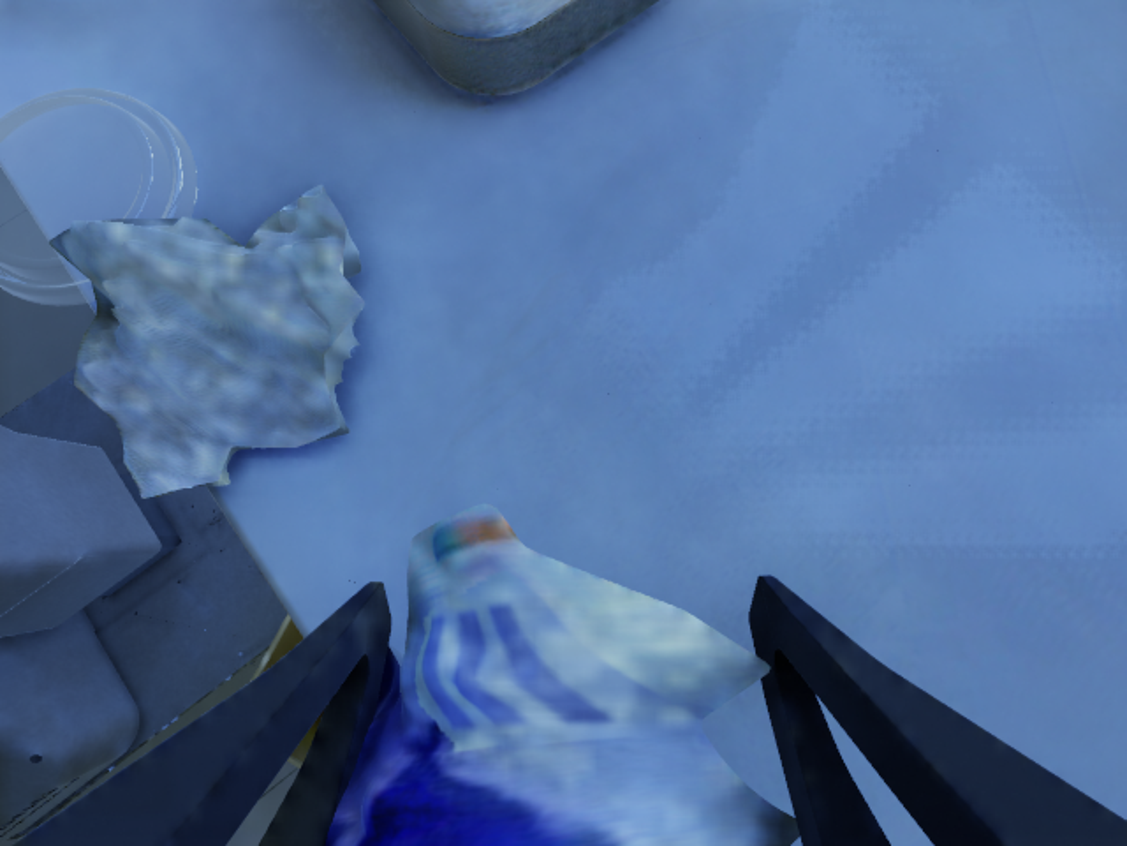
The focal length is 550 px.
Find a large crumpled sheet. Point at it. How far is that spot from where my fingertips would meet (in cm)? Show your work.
Where the fingertips would meet: at (568, 598), depth ≈ 12.4 cm
Large crumpled sheet: at (212, 371), depth ≈ 18.0 cm
Ahead = object depth - fingertip depth = 18.0 - 12.4 = 5.6 cm
Right of the fingertips ≈ -11.6 cm
Down from the fingertips ≈ -5.7 cm
Total distance = √(ahead² + right² + down²) = √(5.6² + (-11.6)² + (-5.7)²) = 14.1 cm
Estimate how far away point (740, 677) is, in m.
0.107
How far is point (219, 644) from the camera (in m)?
0.718
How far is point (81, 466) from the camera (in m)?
0.647
